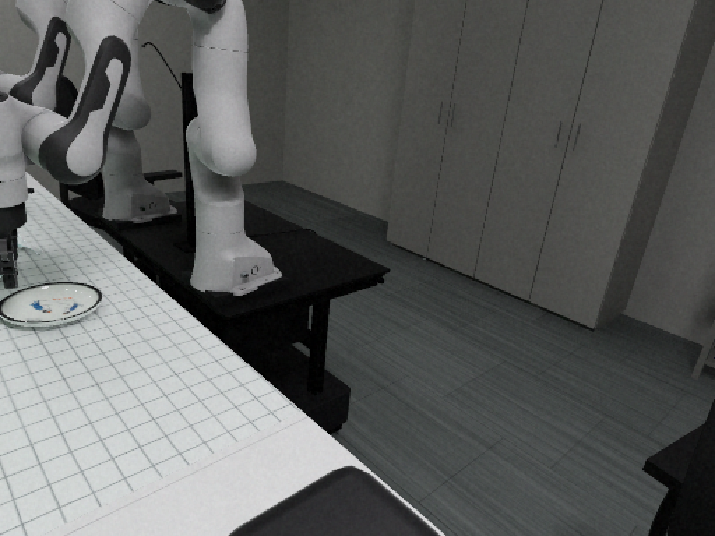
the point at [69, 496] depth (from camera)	65.3 centimetres
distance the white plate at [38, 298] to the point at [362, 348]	157.9 centimetres
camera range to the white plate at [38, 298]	110.4 centimetres
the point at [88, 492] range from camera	66.2 centimetres
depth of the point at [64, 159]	83.0 centimetres
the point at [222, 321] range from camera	118.5 centimetres
